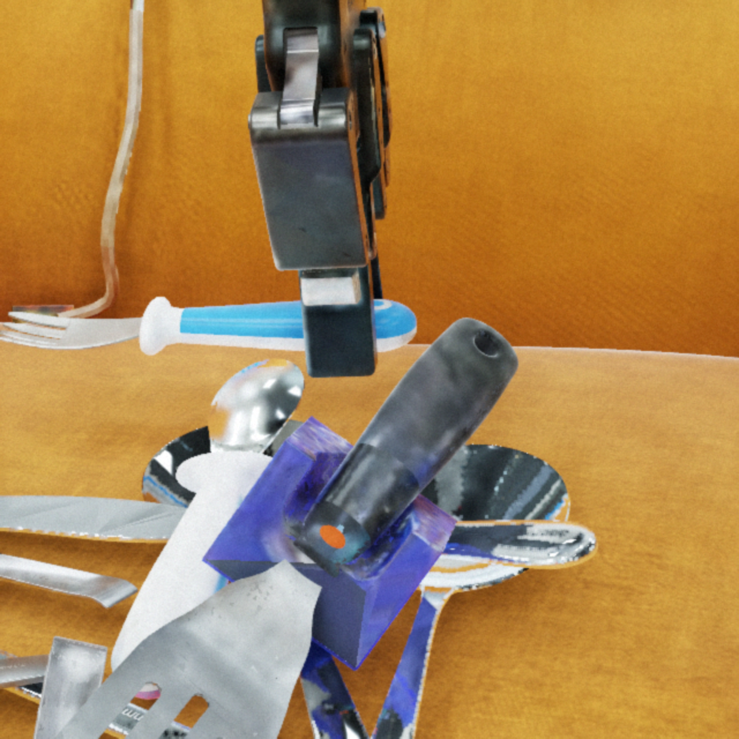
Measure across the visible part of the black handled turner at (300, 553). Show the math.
Physical size ~ 4.7 cm
Endpoints: (239, 506), (390, 623)
Size in pixels = sqrt((390 - 239)**2 + (623 - 506)**2) = 191 px
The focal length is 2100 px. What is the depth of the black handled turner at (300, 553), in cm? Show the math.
Distance from the camera = focal length * physical size / size in pixels = 2100 * 4.7 / 191 = 51.7 cm
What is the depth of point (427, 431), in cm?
54.9
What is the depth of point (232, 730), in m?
0.498
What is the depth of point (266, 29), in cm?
59.5
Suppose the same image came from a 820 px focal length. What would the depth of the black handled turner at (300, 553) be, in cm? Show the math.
Distance from the camera = focal length * physical size / size in pixels = 820 * 4.7 / 191 = 20.2 cm
